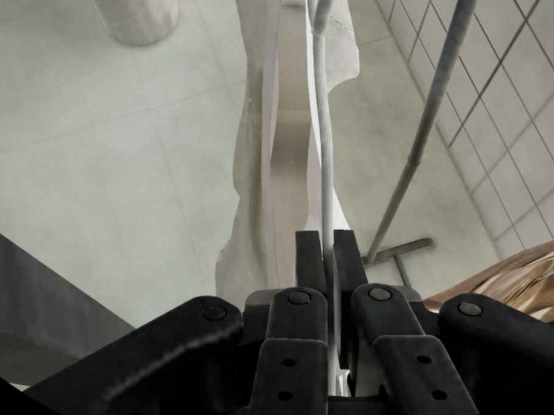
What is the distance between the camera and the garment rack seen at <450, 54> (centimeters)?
approximately 77.8 cm
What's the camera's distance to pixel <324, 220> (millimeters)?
approximately 165 mm
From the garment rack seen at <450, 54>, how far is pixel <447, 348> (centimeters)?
approximately 71.2 cm
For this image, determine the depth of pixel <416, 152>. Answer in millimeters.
approximately 1025 mm
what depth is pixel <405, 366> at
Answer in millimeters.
approximately 102 mm
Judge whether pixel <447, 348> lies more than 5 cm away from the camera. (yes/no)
yes
